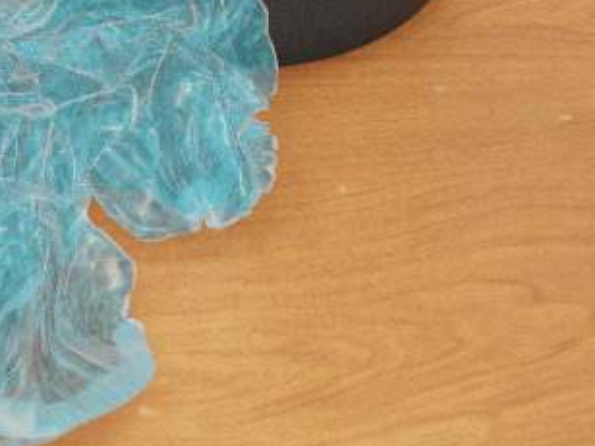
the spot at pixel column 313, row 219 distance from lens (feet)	7.9
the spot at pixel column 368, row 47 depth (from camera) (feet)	8.1
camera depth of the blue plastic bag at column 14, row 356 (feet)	7.4
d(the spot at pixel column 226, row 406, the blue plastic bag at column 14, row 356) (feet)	0.3
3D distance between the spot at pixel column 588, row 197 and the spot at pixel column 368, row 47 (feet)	0.4
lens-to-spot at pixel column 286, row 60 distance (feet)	8.1
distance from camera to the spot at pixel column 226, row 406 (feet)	7.6
